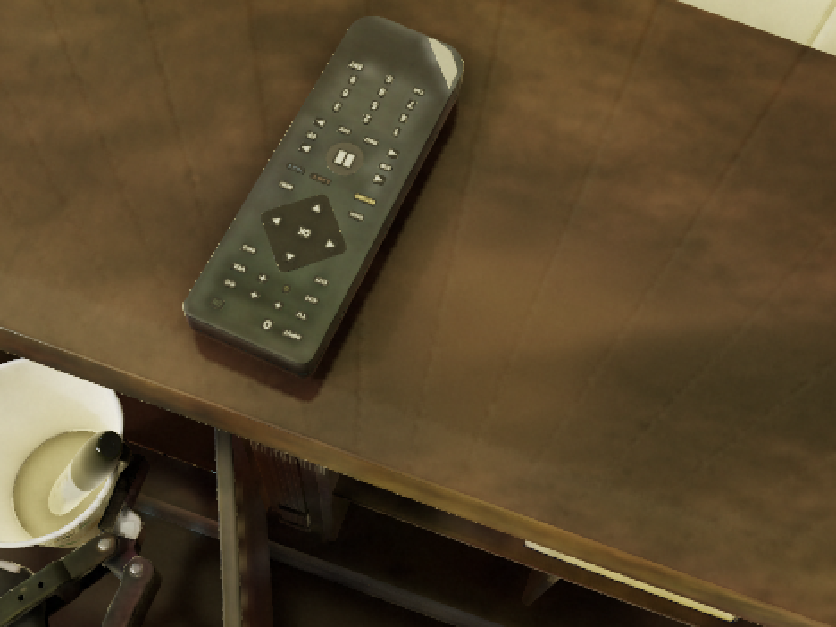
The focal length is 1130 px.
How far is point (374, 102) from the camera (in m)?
0.49
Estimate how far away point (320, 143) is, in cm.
47.7
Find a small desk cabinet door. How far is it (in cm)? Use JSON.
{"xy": [245, 552], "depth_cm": 48.4}
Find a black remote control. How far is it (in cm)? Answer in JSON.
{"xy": [286, 268], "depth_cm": 44.9}
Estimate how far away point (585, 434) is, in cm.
46.4
